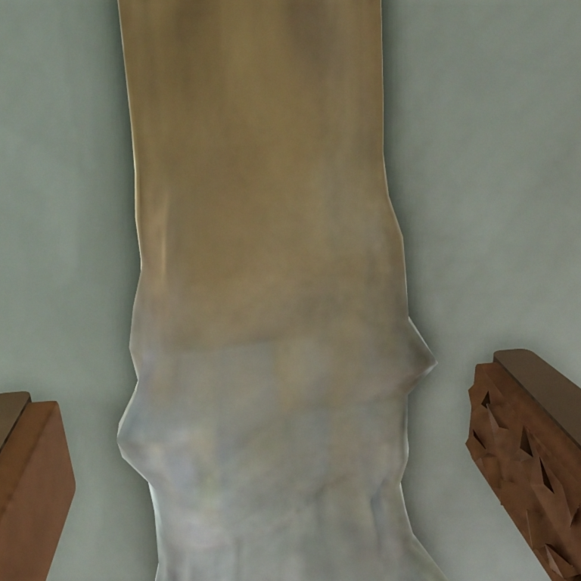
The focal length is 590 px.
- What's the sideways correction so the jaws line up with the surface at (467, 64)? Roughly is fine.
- Just about 1 in right.
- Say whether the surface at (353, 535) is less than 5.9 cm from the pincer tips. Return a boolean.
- True
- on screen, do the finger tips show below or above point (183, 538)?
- In the 2D image, the finger tips are above point (183, 538).
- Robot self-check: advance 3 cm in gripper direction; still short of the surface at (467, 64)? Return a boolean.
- False
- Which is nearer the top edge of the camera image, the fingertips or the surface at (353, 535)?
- The fingertips are closer to the top edge than the surface at (353, 535).
